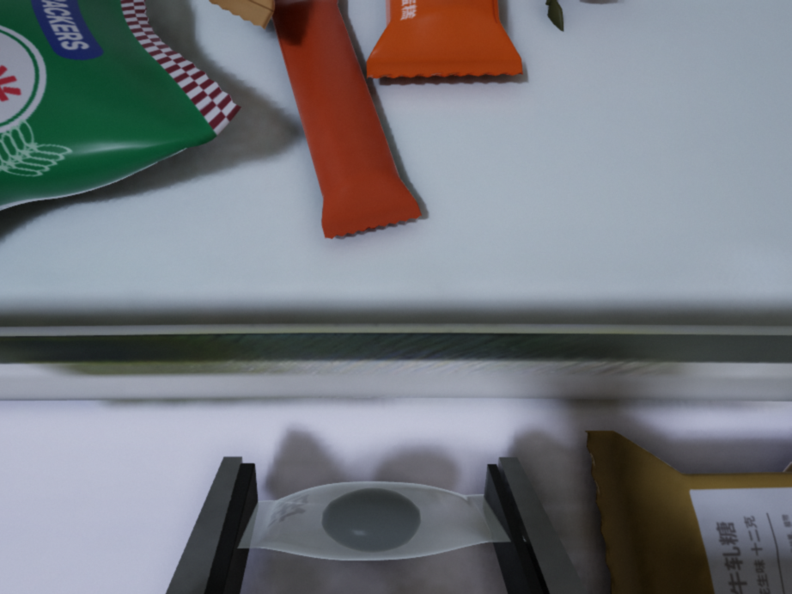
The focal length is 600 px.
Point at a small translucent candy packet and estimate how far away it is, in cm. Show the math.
Position in the image: (306, 520)
Edges: (249, 520), (499, 520)
Span in pixels = 499 - 249 = 250 px
Actual span: about 5.1 cm
Distance = focal length * actual span / span in pixels = 600 * 5.1 / 250 = 12.2 cm
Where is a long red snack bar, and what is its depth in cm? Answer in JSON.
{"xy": [326, 57], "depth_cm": 20.0}
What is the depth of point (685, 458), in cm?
15.1
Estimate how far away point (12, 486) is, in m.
0.15
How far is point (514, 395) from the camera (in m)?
0.16
